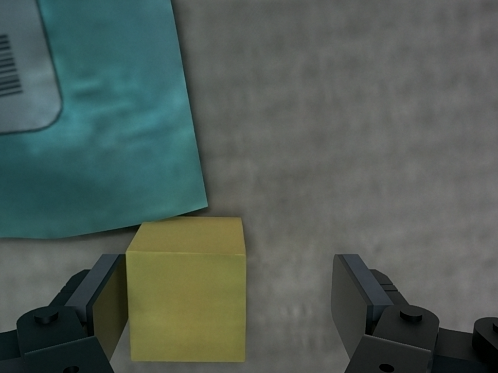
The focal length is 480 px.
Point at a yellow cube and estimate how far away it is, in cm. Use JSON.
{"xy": [164, 254], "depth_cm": 13.6}
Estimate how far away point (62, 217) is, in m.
0.161
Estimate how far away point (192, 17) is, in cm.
15.5
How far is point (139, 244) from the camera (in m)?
0.140
